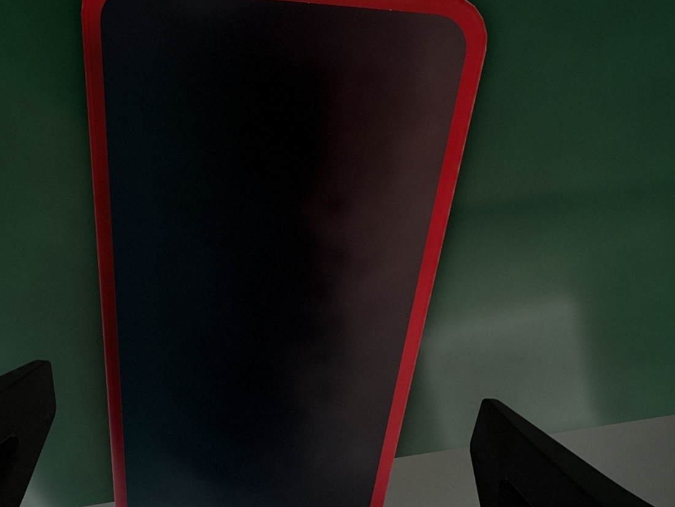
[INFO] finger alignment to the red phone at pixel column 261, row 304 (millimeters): left: 2, up: 8
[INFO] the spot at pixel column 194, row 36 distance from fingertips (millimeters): 77
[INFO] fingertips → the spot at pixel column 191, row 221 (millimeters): 43
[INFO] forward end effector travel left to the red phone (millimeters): 25
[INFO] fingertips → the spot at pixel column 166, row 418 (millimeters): 49
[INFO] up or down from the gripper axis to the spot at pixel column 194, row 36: up
